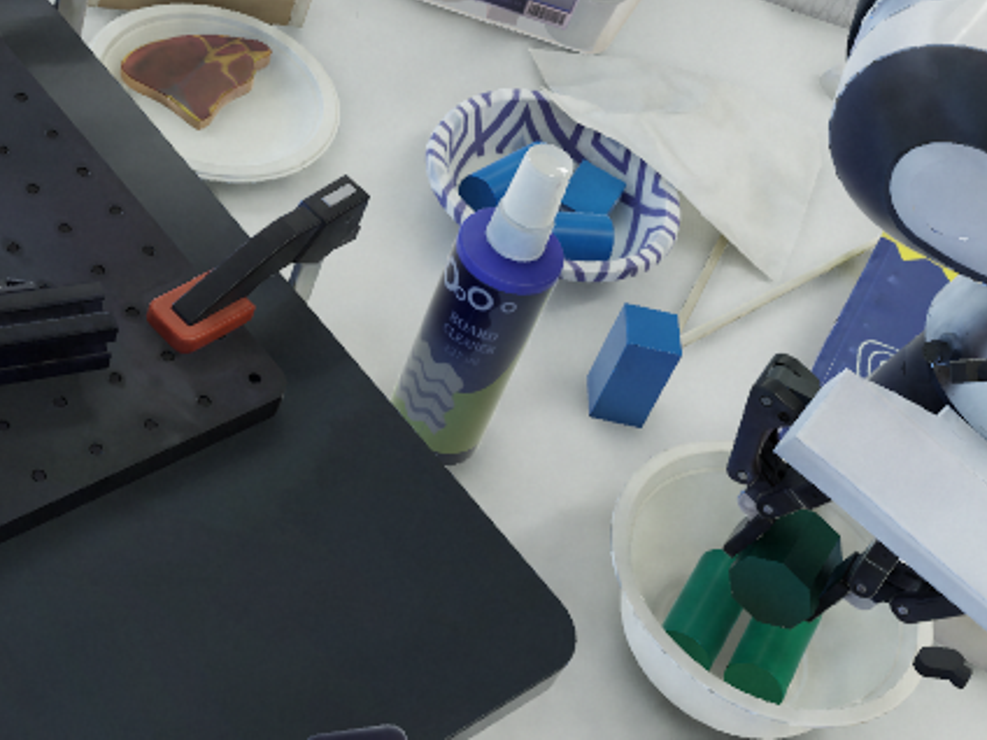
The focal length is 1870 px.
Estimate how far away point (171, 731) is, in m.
0.643
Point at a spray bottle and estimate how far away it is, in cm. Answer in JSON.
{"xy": [499, 259], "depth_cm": 85.4}
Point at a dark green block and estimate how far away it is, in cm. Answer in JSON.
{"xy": [799, 561], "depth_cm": 83.2}
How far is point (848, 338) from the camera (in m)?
1.019
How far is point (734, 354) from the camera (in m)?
1.050
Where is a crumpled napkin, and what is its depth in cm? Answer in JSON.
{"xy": [771, 161], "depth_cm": 116.4}
